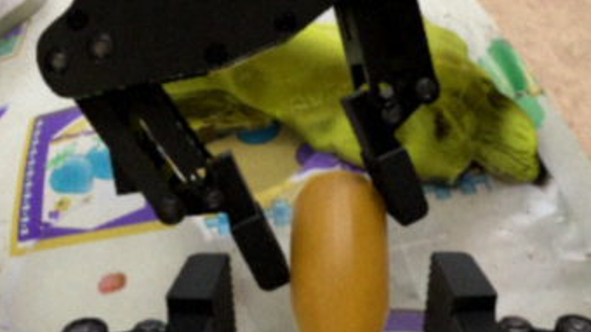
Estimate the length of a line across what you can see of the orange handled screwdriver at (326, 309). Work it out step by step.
Physical size: about 2.2 cm
Opposite edges: (290, 309), (389, 309)
Apparent size = 389 - 290 = 99 px
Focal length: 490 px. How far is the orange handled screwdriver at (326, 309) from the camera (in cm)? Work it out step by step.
Distance = focal length * physical size / apparent size = 490 * 2.2 / 99 = 10.9 cm
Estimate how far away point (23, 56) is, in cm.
37.2
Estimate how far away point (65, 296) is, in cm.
26.8
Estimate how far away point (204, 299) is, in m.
0.08
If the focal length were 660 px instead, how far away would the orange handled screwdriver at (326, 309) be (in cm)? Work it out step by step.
Distance = focal length * physical size / apparent size = 660 * 2.2 / 99 = 14.7 cm
